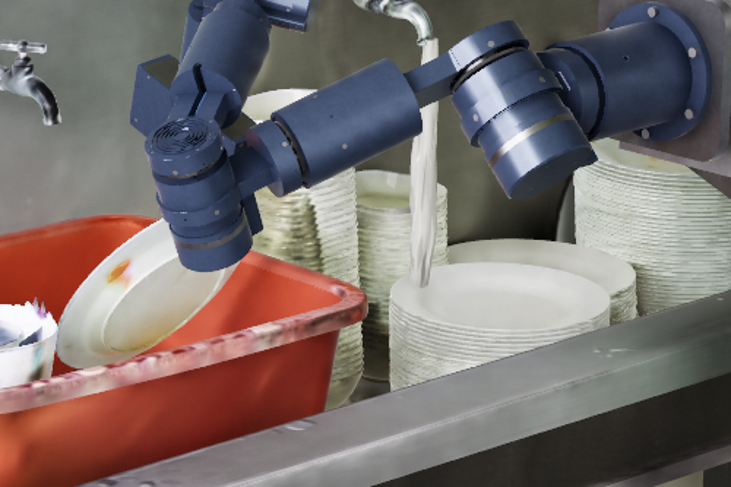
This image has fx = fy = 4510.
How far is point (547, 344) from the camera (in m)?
5.057
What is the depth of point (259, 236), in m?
5.131
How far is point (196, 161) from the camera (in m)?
4.280
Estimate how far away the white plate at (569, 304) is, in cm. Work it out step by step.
Physical size ≈ 25.0 cm
Edge pixels: (390, 296), (609, 296)
Apparent size = 609 − 390 = 219 px
Distance = focal length × physical size / apparent size = 4510 × 25.0 / 219 = 514.8 cm
